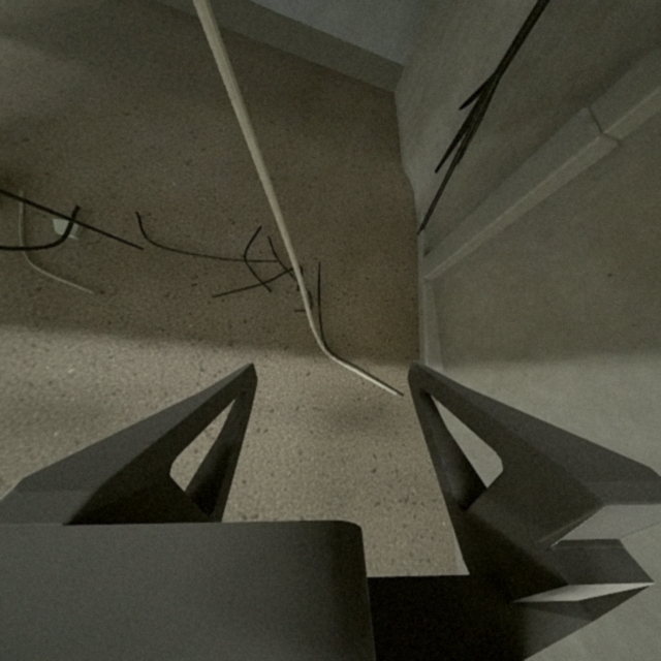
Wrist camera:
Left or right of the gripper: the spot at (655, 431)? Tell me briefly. Should be right.
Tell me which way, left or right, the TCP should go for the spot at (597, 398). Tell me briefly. Looks like right.
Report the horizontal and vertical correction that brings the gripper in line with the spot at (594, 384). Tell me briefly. You'd go 16.0 inches right and 5.9 inches down.
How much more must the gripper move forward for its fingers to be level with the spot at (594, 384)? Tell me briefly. About 4.9 inches, forward only.
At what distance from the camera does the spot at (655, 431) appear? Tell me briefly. About 9.9 inches.
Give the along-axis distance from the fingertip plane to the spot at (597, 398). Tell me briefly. 4.4 inches more.
